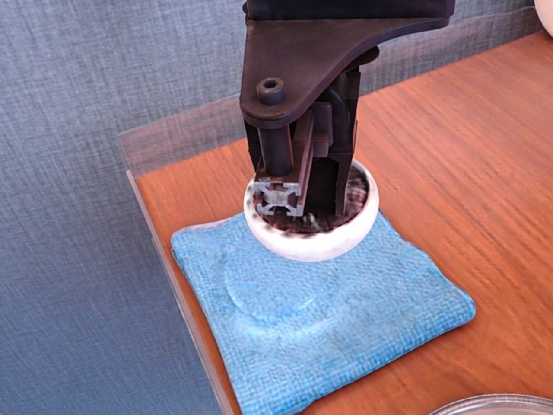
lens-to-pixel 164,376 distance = 66.8 centimeters
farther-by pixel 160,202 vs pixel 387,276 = 6.5 centimeters
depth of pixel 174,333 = 61.6 centimeters
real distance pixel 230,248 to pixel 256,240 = 1.4 centimeters
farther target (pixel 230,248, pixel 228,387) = Pixel 230,248
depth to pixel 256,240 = 27.8 centimeters
